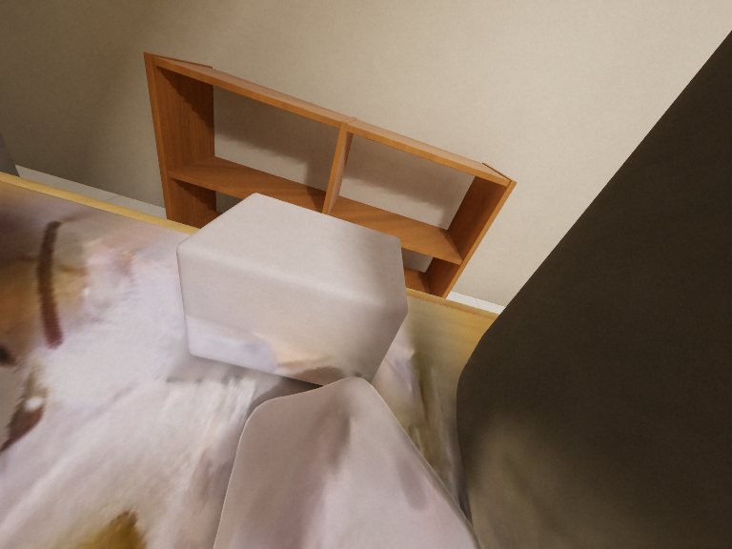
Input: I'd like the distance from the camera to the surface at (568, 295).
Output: Roughly 121 mm.
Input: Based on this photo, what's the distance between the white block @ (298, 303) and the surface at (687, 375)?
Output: Roughly 151 mm.
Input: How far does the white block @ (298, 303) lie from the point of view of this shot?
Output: Roughly 148 mm.
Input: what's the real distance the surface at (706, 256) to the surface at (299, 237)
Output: Roughly 178 mm.
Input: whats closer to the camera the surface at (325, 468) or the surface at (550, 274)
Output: The surface at (325, 468).
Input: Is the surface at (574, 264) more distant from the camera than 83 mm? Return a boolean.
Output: True
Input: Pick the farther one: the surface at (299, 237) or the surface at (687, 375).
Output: The surface at (299, 237).
